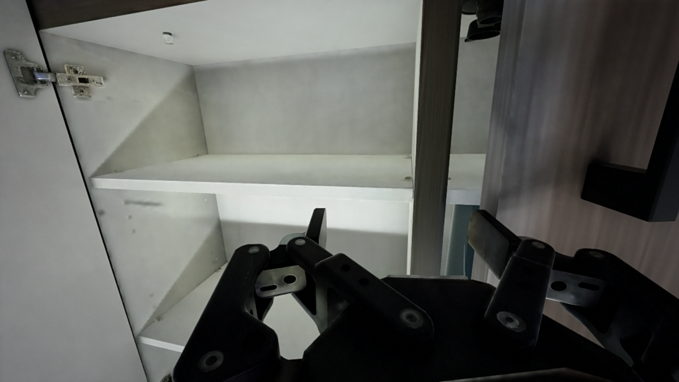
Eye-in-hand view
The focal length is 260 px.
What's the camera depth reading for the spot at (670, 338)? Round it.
3 in, roughly.
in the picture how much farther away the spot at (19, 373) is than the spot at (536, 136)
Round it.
10 in more distance.
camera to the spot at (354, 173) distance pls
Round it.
17 in from the camera.
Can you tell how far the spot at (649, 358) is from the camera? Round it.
Maybe 3 in.
